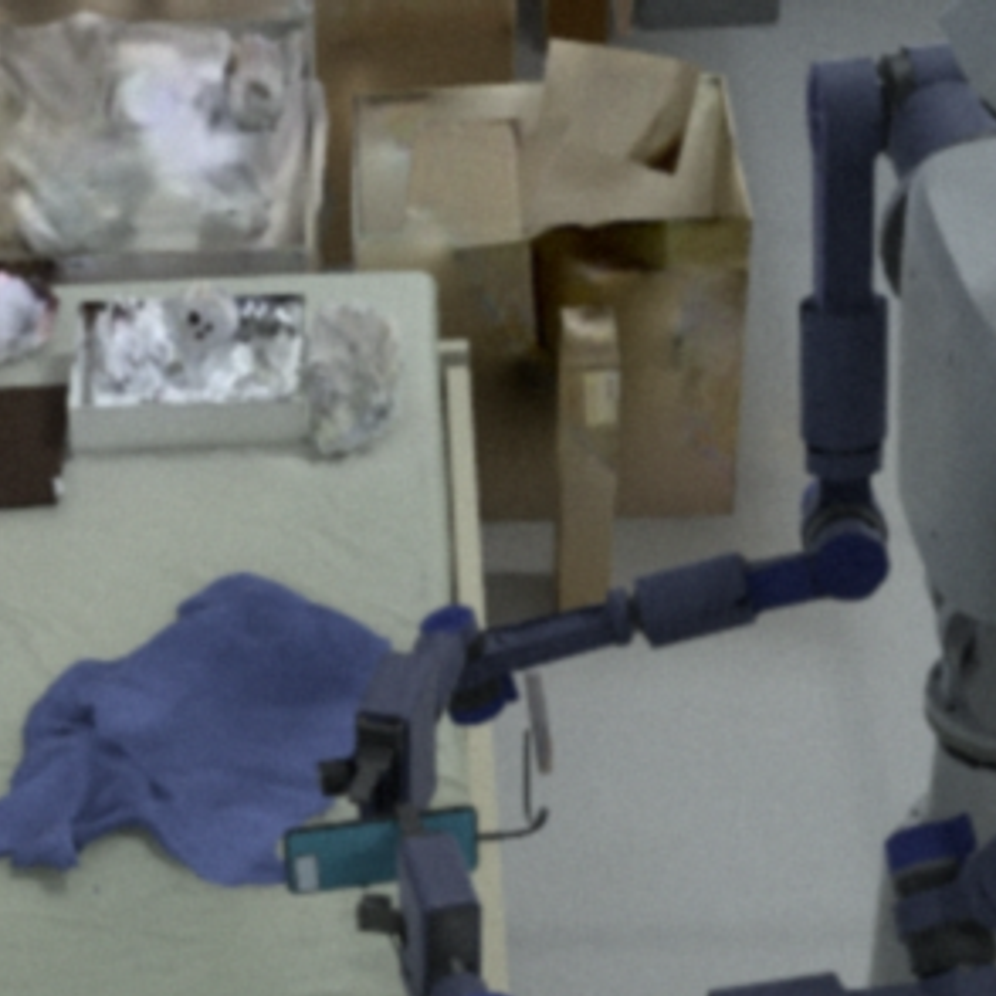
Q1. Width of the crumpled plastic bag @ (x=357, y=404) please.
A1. Something like 0.12 m.

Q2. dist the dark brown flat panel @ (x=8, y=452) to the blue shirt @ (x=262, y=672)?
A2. That's roughly 0.55 m.

